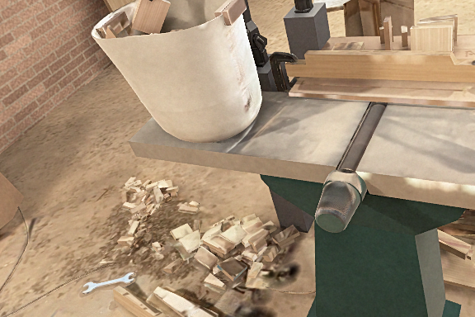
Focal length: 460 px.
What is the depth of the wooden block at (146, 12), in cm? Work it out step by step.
True span ≈ 8.8 cm
Edges: (136, 8), (164, 19)
Span in pixels = sqrt((164 - 136)^2 + (19 - 8)^2) = 30 px
Depth = focal length * true span / span in pixels = 460 * 8.8 / 30 = 134.9 cm
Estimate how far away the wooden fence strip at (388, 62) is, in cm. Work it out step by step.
True span ≈ 8.8 cm
Edges: (388, 80), (389, 50)
Span in pixels = sqrt((389 - 388)^2 + (80 - 50)^2) = 30 px
Depth = focal length * true span / span in pixels = 460 * 8.8 / 30 = 134.9 cm
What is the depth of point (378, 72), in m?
1.40
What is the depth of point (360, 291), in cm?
153.8
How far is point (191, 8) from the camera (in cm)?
144.0
